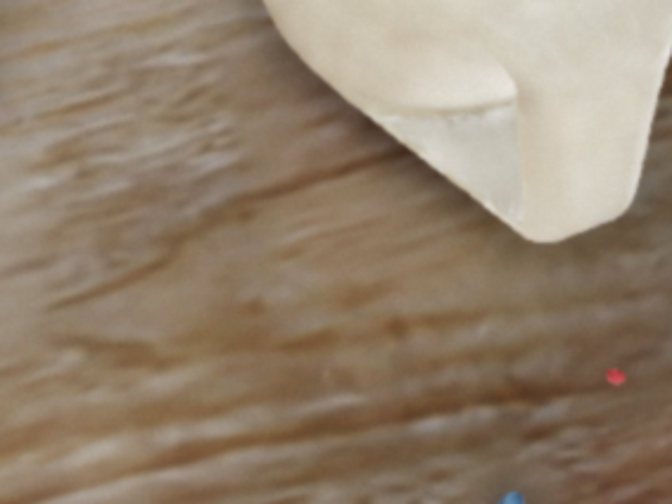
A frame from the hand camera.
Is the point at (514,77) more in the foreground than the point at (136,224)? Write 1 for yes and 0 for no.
1

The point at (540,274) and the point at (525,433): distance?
35 mm

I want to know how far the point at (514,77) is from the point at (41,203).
128 mm

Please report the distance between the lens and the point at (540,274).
304 mm

